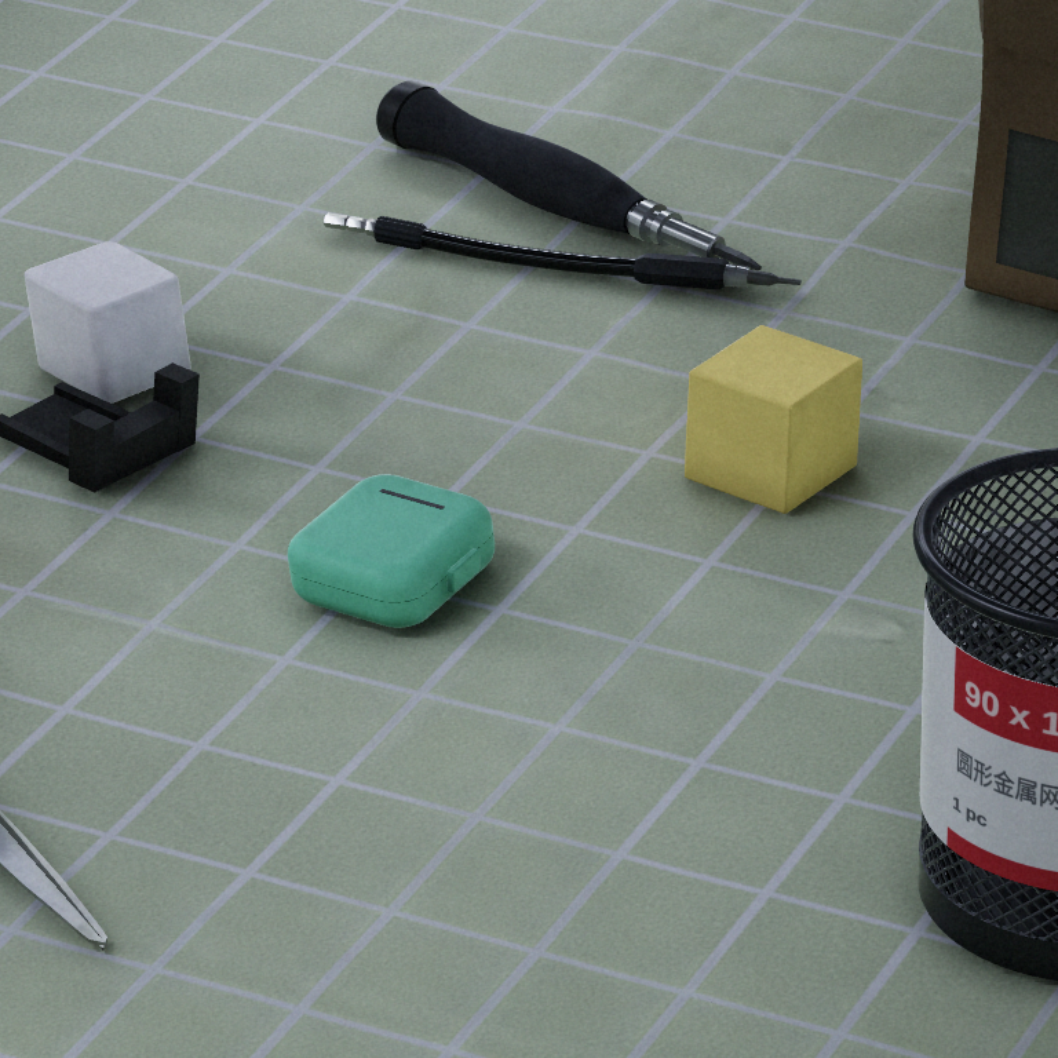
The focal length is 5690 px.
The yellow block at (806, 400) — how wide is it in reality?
0.05 meters.
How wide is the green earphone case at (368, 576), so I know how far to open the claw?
0.05 meters.
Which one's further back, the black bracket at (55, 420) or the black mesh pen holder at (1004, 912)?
The black bracket.
